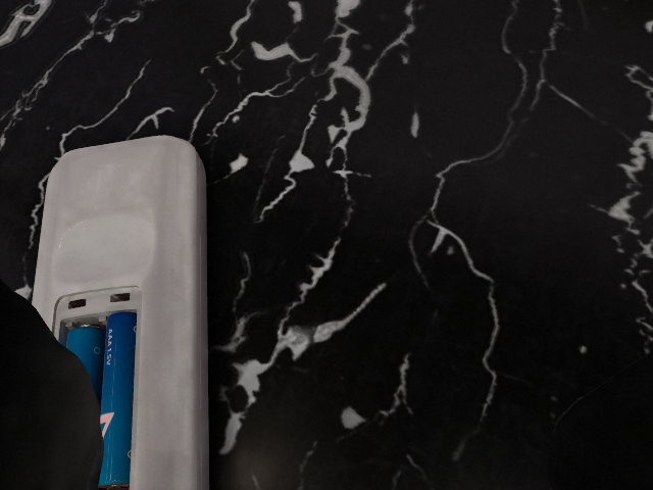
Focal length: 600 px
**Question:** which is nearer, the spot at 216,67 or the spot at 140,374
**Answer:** The spot at 140,374.

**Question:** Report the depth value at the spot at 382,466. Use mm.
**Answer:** Roughly 153 millimeters.

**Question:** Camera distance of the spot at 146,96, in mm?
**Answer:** Roughly 217 millimeters.

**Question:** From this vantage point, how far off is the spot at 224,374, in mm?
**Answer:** Roughly 169 millimeters.

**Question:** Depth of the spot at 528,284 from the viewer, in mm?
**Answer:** Roughly 167 millimeters.

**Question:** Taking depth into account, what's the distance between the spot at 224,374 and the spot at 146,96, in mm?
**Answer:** Roughly 109 millimeters.

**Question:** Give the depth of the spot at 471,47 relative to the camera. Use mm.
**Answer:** Roughly 205 millimeters.

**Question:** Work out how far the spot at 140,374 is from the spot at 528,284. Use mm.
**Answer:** Roughly 107 millimeters.

